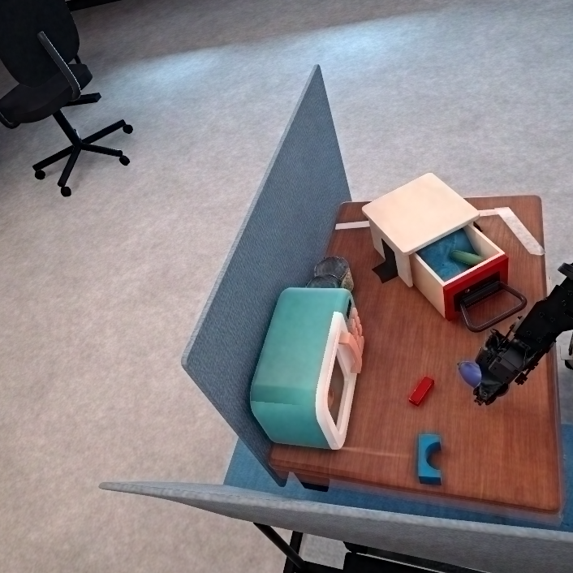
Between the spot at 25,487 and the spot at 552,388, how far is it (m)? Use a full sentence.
distance from the spot at 552,388 to the spot at 25,487 is roughly 1.64 m
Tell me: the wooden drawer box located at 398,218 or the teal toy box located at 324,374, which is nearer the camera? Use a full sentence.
Between the wooden drawer box located at 398,218 and the teal toy box located at 324,374, the lens is nearest to the teal toy box.
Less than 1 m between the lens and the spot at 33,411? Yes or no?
No
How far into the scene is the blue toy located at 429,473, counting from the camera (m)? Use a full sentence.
The distance between the camera and the blue toy located at 429,473 comes out to 0.66 m.
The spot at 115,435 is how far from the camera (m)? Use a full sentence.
From where the picture was taken, the spot at 115,435 is about 1.70 m away.
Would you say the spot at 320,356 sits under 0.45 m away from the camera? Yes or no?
No
